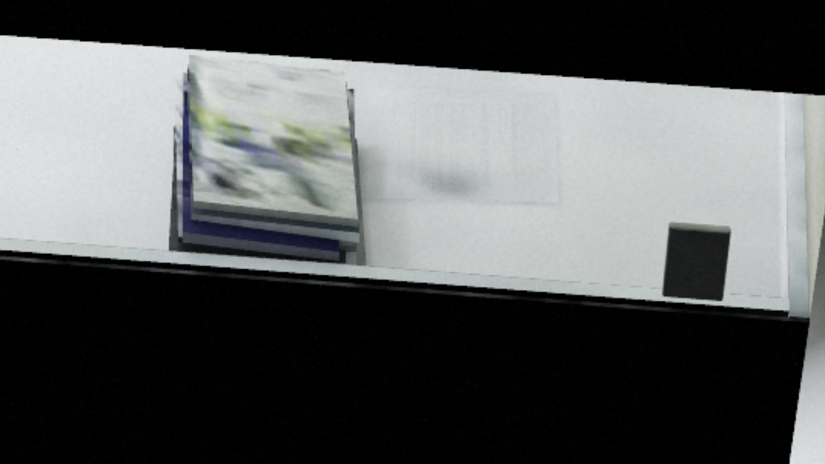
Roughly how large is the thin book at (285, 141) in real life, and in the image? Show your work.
Actual span ≈ 20.9 cm
Edge pixels: (192, 131), (351, 149)
Span in the image = √((351 - 192)² + (149 - 131)²) = 160 px
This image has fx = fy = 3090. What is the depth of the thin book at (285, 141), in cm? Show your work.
Depth = focal length × actual span / span in the image = 3090 × 20.9 / 160 = 403.6 cm
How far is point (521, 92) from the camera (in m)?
4.296
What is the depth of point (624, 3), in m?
3.545
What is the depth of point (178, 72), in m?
4.322
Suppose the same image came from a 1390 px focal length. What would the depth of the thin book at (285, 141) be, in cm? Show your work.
Depth = focal length × actual span / span in the image = 1390 × 20.9 / 160 = 181.6 cm
